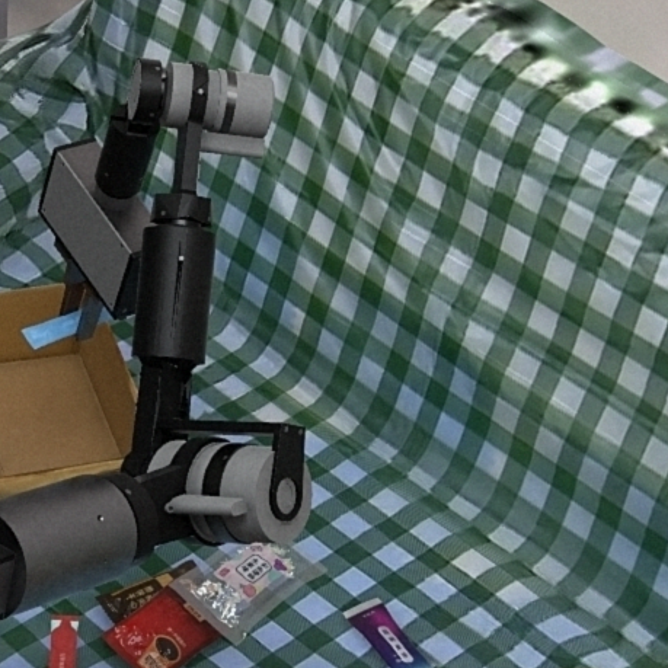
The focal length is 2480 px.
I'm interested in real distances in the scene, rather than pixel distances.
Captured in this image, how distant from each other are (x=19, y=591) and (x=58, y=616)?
0.547 m

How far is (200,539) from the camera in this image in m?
2.008

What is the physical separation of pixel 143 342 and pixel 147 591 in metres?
0.386

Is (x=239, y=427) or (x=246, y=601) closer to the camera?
(x=239, y=427)

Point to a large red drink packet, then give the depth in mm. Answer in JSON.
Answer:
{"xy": [171, 646], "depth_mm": 2306}

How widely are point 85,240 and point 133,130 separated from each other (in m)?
0.143

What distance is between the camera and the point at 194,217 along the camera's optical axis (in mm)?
2065

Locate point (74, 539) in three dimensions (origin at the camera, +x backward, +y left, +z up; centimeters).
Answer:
(-183.5, 19.2, -15.2)

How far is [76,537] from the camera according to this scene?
6.024 feet

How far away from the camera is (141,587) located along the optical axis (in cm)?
236.0

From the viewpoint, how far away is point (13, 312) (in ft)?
8.303

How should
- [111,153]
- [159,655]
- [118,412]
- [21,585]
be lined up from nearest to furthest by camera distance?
[21,585]
[111,153]
[159,655]
[118,412]

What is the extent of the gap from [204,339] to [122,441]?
0.430m

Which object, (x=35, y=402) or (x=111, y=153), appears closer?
(x=111, y=153)

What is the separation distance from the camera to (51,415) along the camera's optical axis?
99.21 inches

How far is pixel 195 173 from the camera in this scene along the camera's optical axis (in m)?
2.076

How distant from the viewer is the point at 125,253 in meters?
2.146

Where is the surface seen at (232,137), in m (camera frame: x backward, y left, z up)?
(-2.101, 0.086, 0.167)
